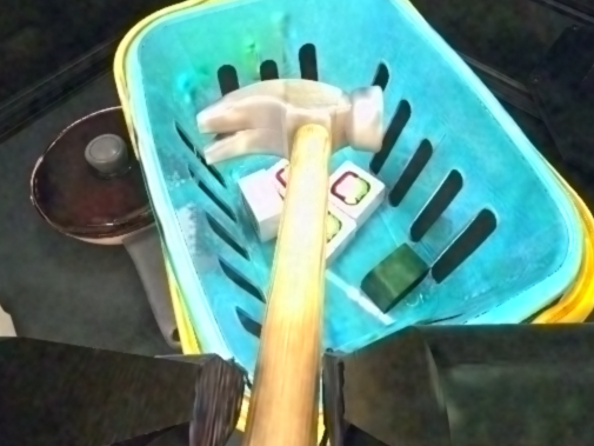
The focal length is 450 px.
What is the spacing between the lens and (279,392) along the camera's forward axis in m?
0.093

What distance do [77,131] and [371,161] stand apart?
226mm

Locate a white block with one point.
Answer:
[344, 186]

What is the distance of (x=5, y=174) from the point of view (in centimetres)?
37.4

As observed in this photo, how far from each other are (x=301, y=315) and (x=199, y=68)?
0.238 metres

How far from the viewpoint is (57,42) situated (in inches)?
15.45

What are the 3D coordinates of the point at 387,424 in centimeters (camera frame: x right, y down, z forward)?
(0.9, 1.9, 4.6)

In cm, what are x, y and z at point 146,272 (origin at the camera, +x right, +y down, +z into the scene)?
(-9.4, 2.9, 29.5)

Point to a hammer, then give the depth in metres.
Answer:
[287,119], 0.165 metres

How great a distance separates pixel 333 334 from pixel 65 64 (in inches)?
13.29

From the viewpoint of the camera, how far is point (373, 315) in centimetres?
30.9

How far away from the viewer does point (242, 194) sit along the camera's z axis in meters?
0.318

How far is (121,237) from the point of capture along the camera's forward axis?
0.313 m

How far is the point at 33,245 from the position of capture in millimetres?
344

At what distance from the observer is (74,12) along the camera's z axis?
386mm

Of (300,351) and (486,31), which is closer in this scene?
(300,351)

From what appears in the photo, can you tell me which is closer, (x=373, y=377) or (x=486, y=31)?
(x=373, y=377)

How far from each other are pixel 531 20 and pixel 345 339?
15.82 inches

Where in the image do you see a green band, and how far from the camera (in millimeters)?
[407,273], 292 millimeters
